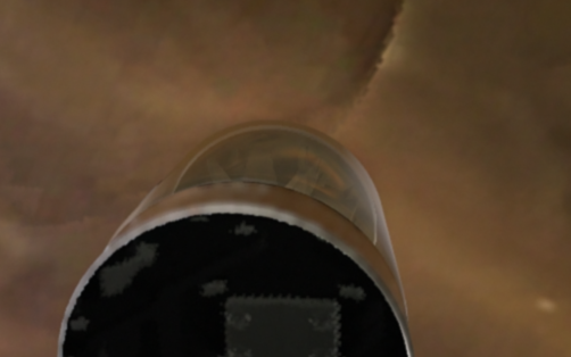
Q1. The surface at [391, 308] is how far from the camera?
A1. The camera is 13.6cm from the surface at [391, 308].

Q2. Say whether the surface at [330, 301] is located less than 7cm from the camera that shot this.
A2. no

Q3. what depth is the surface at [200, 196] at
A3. 14.2cm, roughly.

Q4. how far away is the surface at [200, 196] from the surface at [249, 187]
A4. Roughly 1.1cm in a straight line.

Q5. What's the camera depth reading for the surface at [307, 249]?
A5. Around 13.4cm.

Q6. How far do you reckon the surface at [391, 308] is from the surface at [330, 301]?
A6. That's roughly 1.1cm.

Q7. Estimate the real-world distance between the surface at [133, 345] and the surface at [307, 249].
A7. It comes to 3.9cm.

